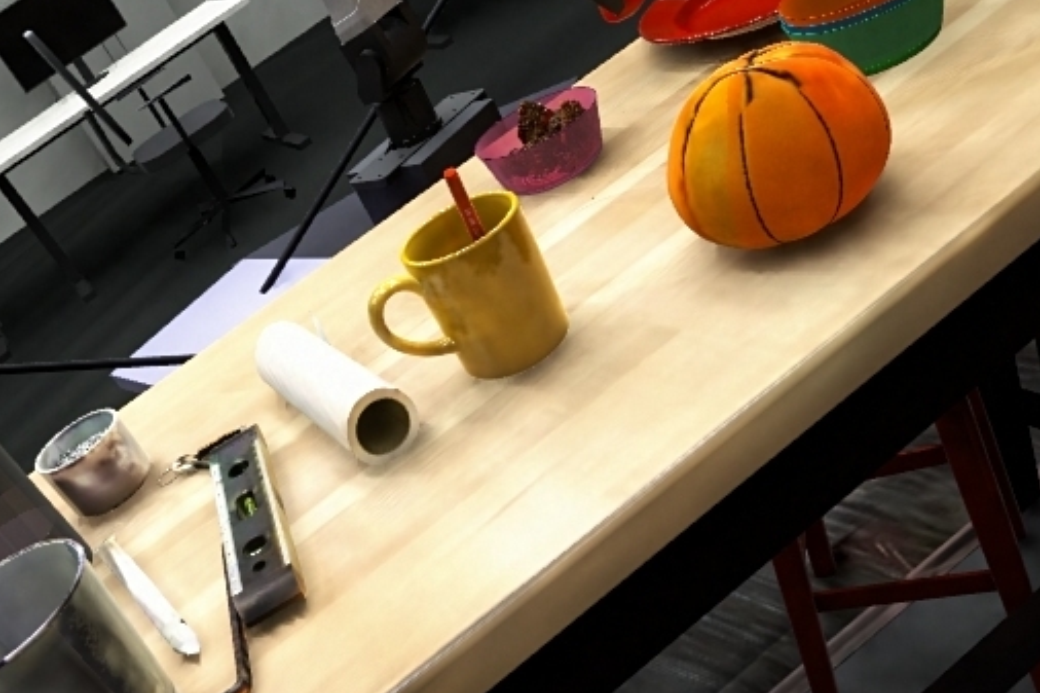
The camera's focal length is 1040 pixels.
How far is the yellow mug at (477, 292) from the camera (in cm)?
68.8
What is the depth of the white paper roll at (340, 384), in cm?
76.9
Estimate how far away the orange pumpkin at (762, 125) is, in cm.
66.6
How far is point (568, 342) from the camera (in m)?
0.717
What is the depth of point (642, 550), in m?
0.569
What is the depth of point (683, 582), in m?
0.612
